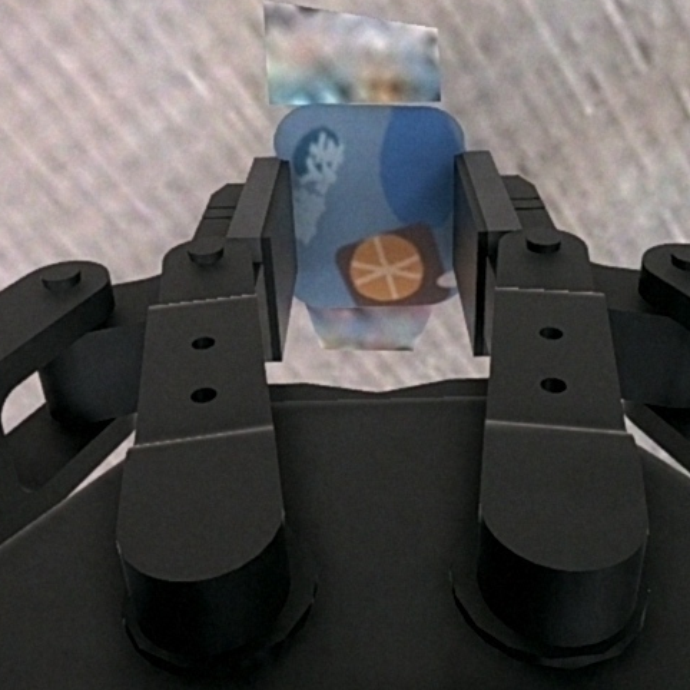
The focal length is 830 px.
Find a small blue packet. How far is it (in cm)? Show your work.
Location: (395, 206)
Endpoints: (290, 178), (453, 168)
Span in the image = sqrt((453 - 290)^2 + (178 - 168)^2) = 163 px
True span: about 2.9 cm
Depth = focal length * true span / span in the image = 830 * 2.9 / 163 = 14.8 cm
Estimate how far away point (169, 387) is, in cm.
7.9
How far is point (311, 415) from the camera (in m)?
0.084
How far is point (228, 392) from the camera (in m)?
0.078
